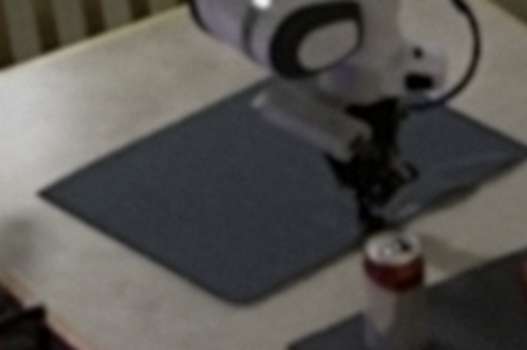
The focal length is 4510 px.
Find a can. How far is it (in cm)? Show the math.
Location: (397, 314)
Endpoints: (363, 299), (427, 295)
Apparent size = sqrt((427 - 363)^2 + (299 - 295)^2) = 64 px
Physical size ≈ 6.4 cm
Depth = focal length * physical size / apparent size = 4510 * 6.4 / 64 = 451.0 cm
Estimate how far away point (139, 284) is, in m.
4.691
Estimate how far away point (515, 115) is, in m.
4.934
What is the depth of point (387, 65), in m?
4.585
